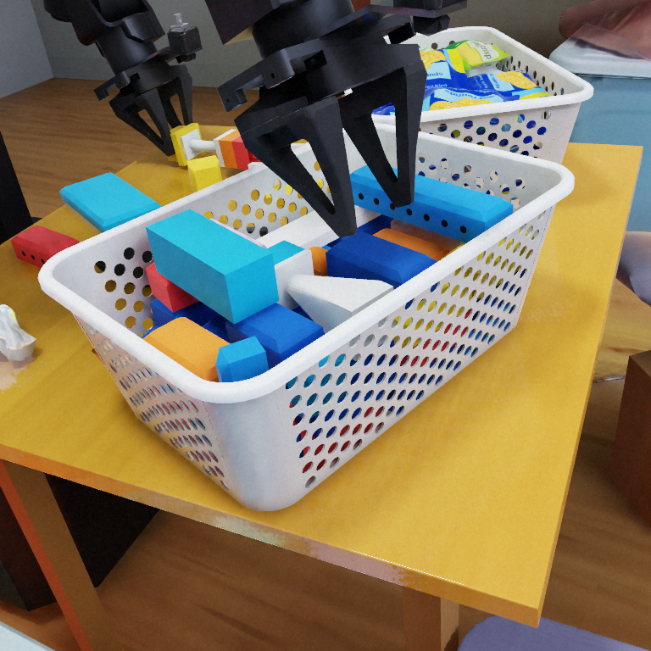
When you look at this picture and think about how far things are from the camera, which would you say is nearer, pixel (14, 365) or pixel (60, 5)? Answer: pixel (14, 365)
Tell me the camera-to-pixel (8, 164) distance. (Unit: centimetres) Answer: 101.9 cm
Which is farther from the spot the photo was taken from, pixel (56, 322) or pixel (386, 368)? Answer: pixel (56, 322)
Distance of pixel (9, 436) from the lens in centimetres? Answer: 48.1 cm
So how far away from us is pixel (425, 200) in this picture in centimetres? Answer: 50.6 cm
